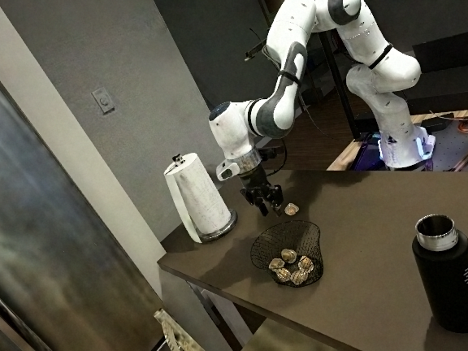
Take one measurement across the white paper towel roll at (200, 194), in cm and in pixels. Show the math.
Actual span ≈ 16.3 cm
Endpoints: (176, 207), (215, 186)
Apparent span = √((215 − 176)² + (207 − 186)²) = 44 px
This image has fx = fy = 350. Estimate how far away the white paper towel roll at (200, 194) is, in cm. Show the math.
Depth = focal length × actual span / apparent span = 350 × 16.3 / 44 = 129.7 cm
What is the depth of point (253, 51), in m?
1.534
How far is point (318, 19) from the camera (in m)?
1.006
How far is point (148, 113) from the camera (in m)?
2.078
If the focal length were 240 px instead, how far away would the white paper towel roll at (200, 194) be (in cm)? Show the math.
Depth = focal length × actual span / apparent span = 240 × 16.3 / 44 = 88.9 cm
